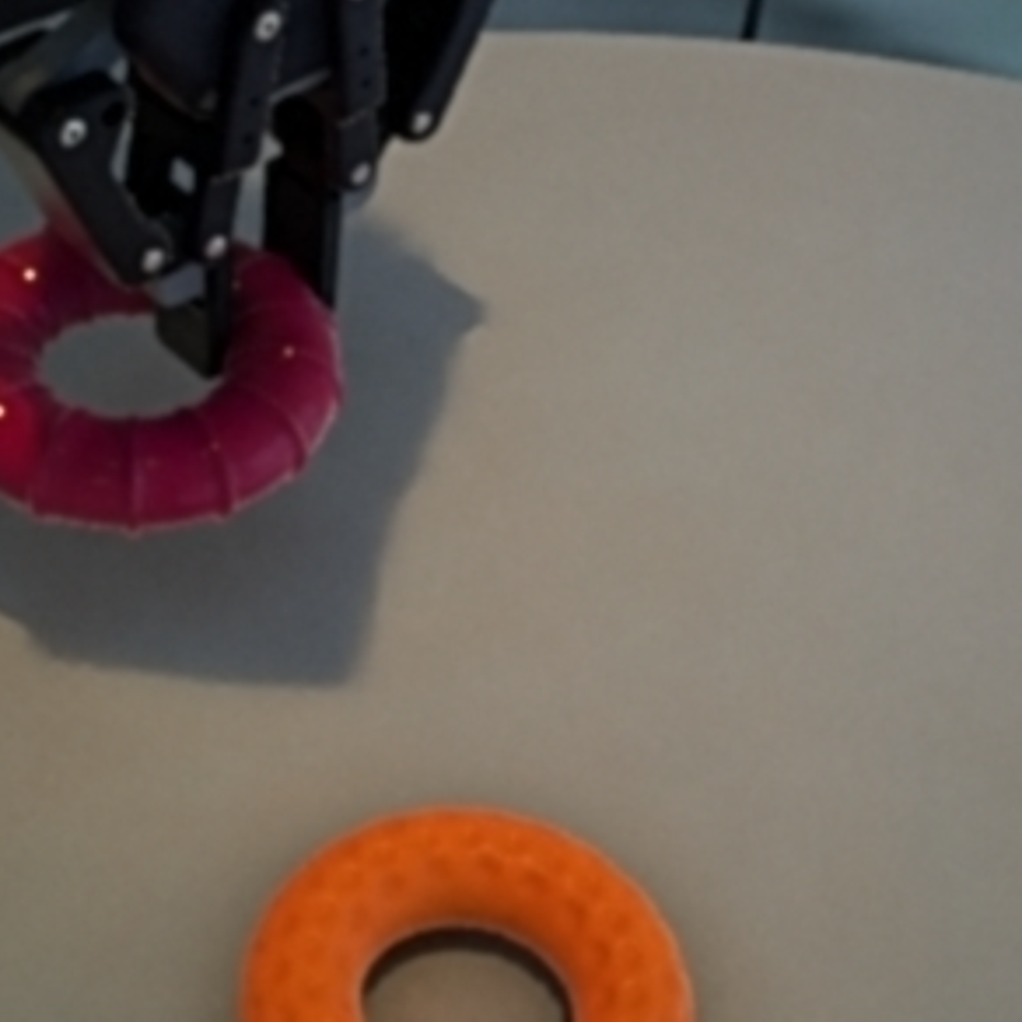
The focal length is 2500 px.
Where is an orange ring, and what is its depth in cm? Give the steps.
Position in the image: (344, 922)
Endpoints: (262, 915), (658, 915)
Apparent size = 658 - 262 = 396 px
Real size ≈ 7.8 cm
Distance from the camera = focal length · real size / apparent size = 2500 · 7.8 / 396 = 49.2 cm
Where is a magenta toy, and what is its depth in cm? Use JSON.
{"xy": [278, 320], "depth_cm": 56.6}
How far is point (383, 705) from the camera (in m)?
0.559
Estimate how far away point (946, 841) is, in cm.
54.4
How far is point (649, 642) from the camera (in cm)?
57.9
